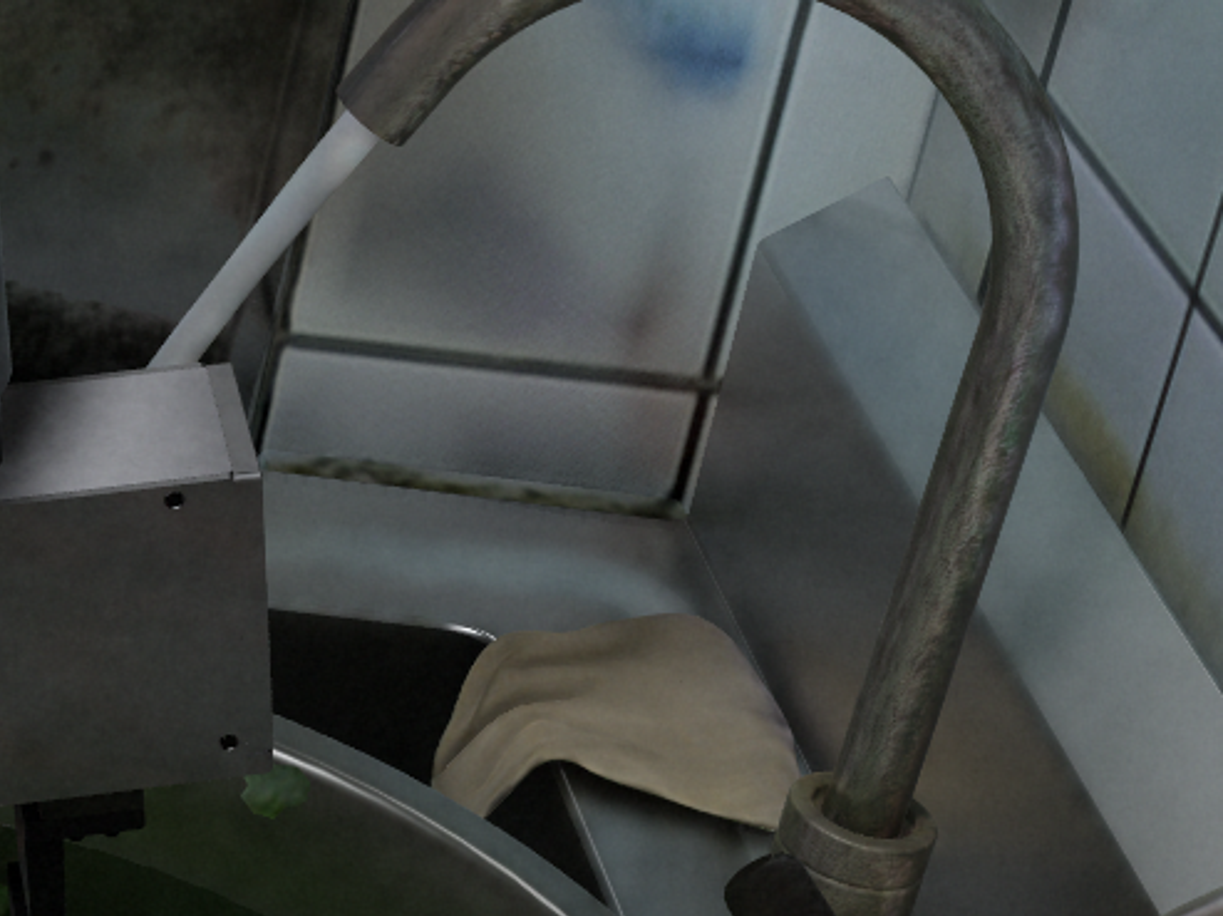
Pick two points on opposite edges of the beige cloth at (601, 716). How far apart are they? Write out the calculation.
Actual size ≈ 10.4 cm
Edge pixels: (453, 710), (788, 724)
Size in pixels = √((788 - 453)² + (724 - 710)²) = 335 px
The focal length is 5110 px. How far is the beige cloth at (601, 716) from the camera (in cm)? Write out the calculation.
Depth = focal length × actual size / size in pixels = 5110 × 10.4 / 335 = 158.6 cm
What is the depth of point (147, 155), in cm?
166.0
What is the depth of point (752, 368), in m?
1.659
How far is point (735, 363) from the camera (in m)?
1.677
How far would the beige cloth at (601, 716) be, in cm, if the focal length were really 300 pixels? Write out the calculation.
Depth = focal length × actual size / size in pixels = 300 × 10.4 / 335 = 9.3 cm
